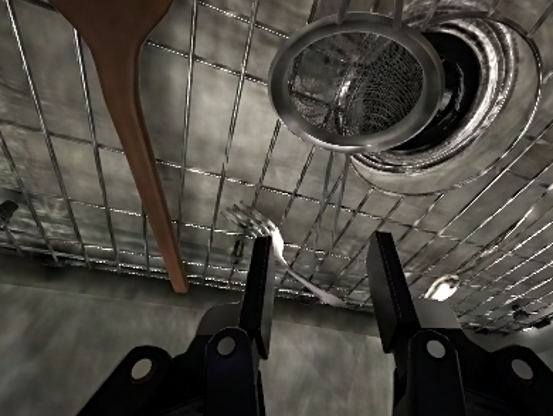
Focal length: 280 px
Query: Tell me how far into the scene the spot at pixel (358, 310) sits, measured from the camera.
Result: Approx. 341 mm
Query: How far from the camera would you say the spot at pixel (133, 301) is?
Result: Approx. 307 mm
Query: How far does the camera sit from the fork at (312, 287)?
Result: Approx. 287 mm
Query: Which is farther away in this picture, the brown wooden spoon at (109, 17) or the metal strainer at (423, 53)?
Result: The brown wooden spoon
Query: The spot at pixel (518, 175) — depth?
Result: Approx. 186 mm
